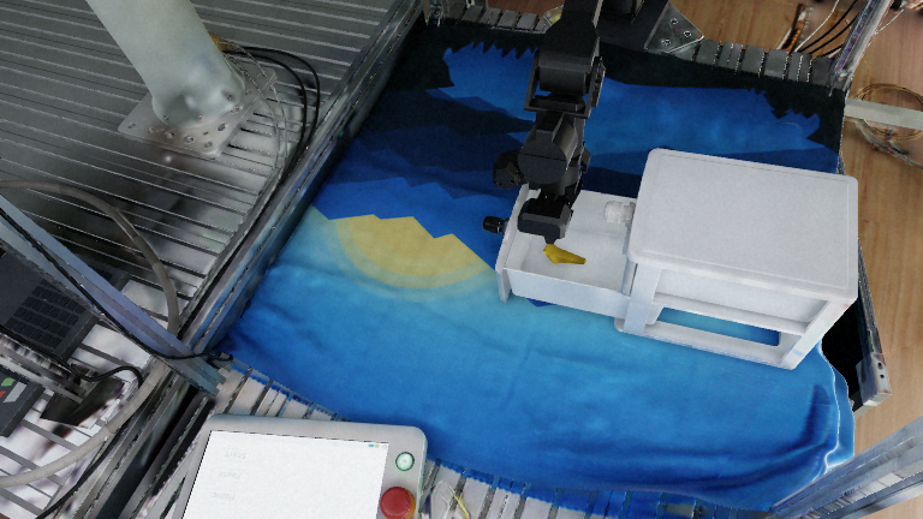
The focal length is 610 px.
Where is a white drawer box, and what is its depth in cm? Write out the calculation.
Pixel: (698, 212)
Endpoints: (482, 223), (857, 278)
Apparent size = sqrt((857 - 482)**2 + (278 - 223)**2) = 379 px
Actual size ~ 46.2 cm
Distance = focal length * actual size / apparent size = 610 * 46.2 / 379 = 74.4 cm
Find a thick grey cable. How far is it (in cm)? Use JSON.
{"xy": [174, 308], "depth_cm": 87.2}
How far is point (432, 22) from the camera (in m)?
1.278
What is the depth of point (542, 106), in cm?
70.7
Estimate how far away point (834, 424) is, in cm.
76.3
